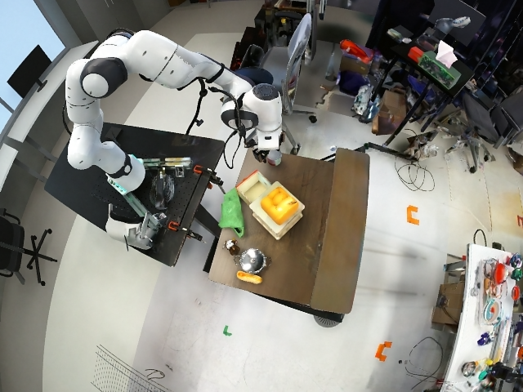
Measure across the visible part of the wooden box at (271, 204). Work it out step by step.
Real span ~ 27.0 cm
Endpoints: (245, 178), (293, 225)
Apparent span = sqrt((293 - 245)**2 + (225 - 178)**2) = 67 px
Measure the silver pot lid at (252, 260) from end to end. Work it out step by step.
Real span ~ 10.0 cm
Endpoints: (240, 260), (266, 260)
Apparent span = 266 - 240 = 26 px
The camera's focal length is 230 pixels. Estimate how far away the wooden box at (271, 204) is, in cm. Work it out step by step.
Distance from the camera = focal length * real span / apparent span = 230 * 27.0 / 67 = 92.7 cm
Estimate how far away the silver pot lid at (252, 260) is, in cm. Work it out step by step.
Distance from the camera = focal length * real span / apparent span = 230 * 10.0 / 26 = 88.5 cm
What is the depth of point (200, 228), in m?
1.690
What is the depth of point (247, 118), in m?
0.604
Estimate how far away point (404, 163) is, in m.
1.725
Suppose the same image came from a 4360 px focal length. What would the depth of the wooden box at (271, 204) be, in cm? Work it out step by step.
Distance from the camera = focal length * real span / apparent span = 4360 * 27.0 / 67 = 1757.0 cm
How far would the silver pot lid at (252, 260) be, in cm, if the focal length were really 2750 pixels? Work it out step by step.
Distance from the camera = focal length * real span / apparent span = 2750 * 10.0 / 26 = 1057.7 cm
